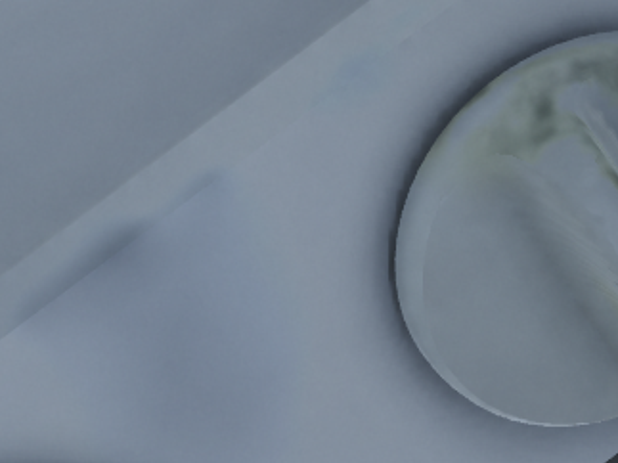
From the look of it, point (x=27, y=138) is 19.5 inches from the camera.
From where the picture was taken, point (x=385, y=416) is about 20.7 inches away.
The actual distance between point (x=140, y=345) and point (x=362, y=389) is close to 1.2 inches.
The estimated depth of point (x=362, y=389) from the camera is 20.6 inches.
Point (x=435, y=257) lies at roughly 20.0 inches from the camera.
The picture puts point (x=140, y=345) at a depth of 20.0 inches.
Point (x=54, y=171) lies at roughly 19.6 inches from the camera.
